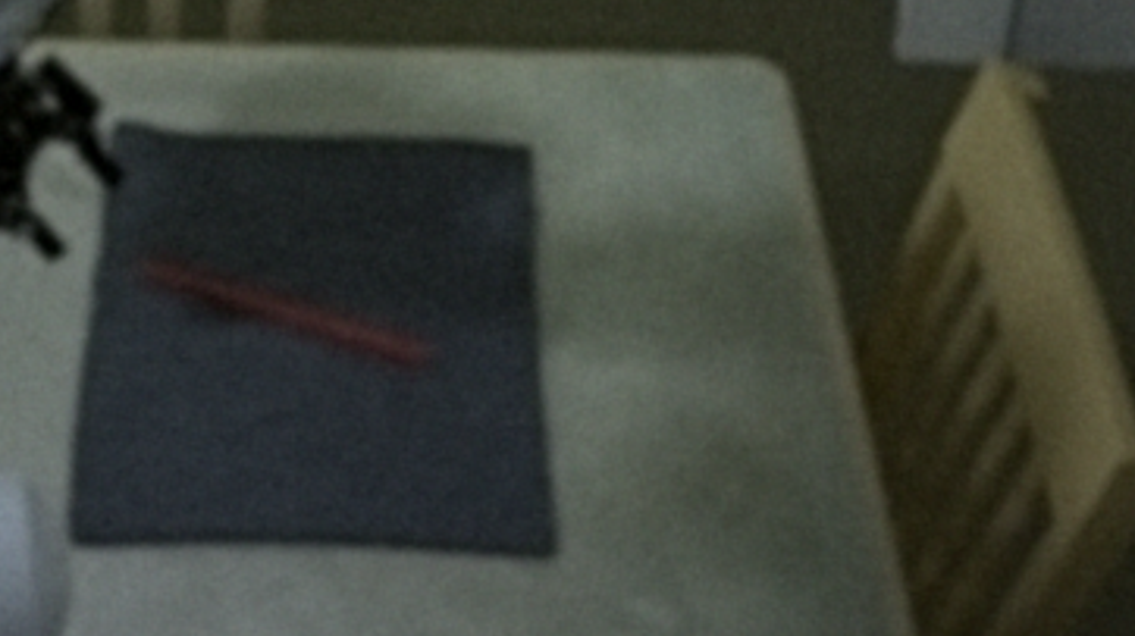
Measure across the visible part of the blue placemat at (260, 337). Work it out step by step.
Real size ≈ 32.7 cm
Edges: (88, 333), (538, 345)
Size in the image = √((538 − 88)² + (345 − 333)²) = 450 px
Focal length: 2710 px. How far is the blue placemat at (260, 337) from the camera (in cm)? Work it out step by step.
Depth = focal length × real size / size in the image = 2710 × 32.7 / 450 = 196.9 cm
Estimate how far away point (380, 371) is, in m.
1.938
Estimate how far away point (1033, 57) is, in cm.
349.4
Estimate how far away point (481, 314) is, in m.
1.986
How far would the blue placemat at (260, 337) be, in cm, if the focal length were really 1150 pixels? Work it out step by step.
Depth = focal length × real size / size in the image = 1150 × 32.7 / 450 = 83.6 cm
